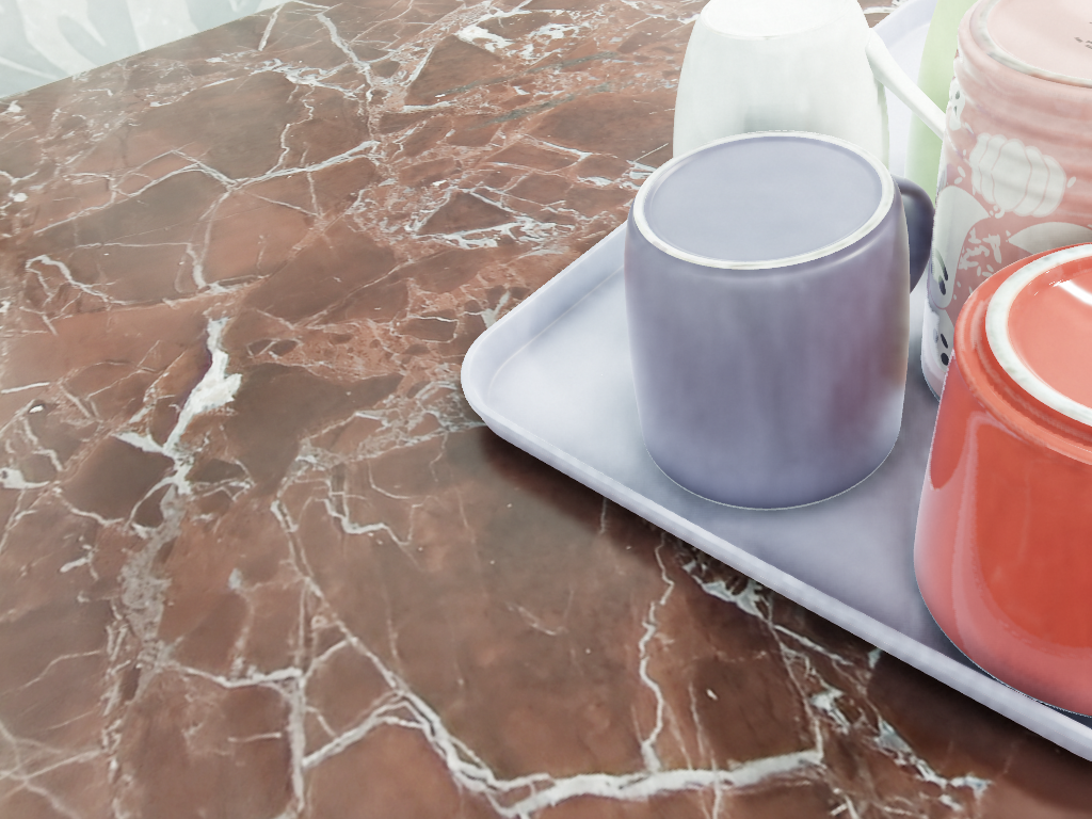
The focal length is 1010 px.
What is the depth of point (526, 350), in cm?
39.2
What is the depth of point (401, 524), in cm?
34.0
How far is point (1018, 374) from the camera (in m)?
0.22
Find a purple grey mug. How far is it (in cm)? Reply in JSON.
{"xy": [737, 326], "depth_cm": 26.9}
